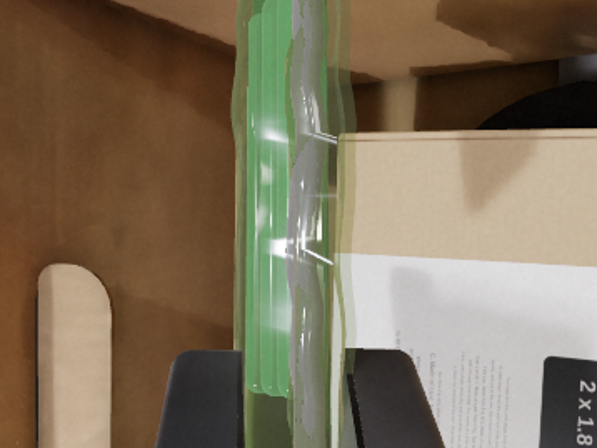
Q: What depth would a depth sensor at the camera report for point <159, 377>, in cm?
A: 34.5 cm
Q: If you stretched a string from point <539, 350> straight to point <4, 313>, how long would it be, in cm?
A: 20.9 cm
Q: What's the as-the-crow-flies distance from point <461, 140> to point <409, 327>, in cm?
A: 8.3 cm
Q: Please tell me the depth of point <461, 140> as seen from the camera. Measure in cm.
A: 34.3 cm
